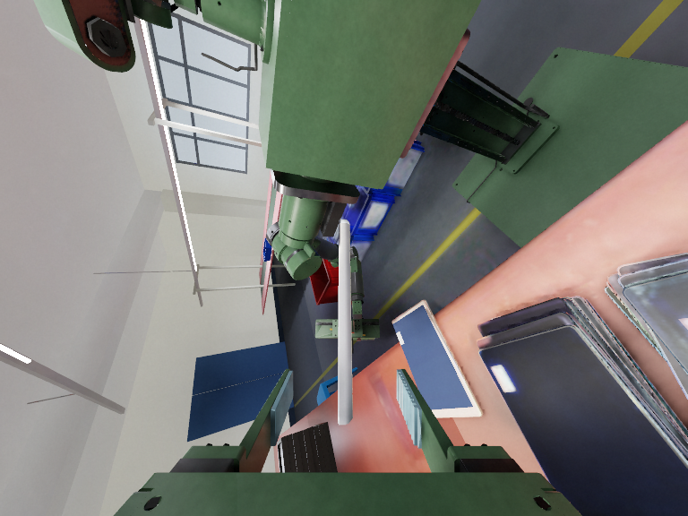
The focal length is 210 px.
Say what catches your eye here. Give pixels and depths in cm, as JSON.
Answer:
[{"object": "blue crate", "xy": [367, 219], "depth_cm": 181.9}]

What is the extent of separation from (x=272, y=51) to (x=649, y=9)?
1.29 metres

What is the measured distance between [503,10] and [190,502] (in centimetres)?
185.2

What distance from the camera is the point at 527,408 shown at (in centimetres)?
33.1

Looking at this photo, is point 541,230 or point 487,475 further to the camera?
point 541,230

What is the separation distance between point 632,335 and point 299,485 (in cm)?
49.2

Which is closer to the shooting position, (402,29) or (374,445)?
(402,29)

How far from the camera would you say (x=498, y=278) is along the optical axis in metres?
0.46

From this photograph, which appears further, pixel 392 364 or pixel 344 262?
pixel 392 364

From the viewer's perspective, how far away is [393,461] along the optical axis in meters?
0.77

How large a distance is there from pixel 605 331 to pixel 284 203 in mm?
561

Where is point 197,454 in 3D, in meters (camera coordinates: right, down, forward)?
(-0.064, 0.087, 0.092)

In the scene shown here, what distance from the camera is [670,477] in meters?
0.22

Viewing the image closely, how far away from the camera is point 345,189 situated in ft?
1.26

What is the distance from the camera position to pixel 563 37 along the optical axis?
0.85m

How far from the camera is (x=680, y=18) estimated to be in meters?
0.63

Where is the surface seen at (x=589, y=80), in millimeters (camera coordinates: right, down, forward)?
(730, -530, 623)

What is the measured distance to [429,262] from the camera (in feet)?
4.77
